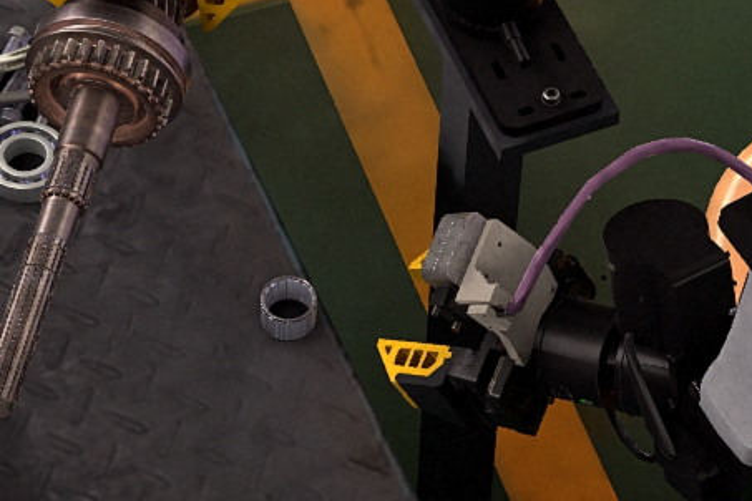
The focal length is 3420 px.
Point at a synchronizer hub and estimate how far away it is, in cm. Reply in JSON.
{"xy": [117, 29], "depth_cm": 173.2}
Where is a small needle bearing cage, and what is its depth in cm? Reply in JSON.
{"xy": [273, 327], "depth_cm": 197.5}
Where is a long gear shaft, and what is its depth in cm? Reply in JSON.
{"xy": [73, 193], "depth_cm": 170.4}
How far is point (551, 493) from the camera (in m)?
2.728
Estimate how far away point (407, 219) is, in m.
2.882
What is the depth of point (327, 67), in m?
2.976
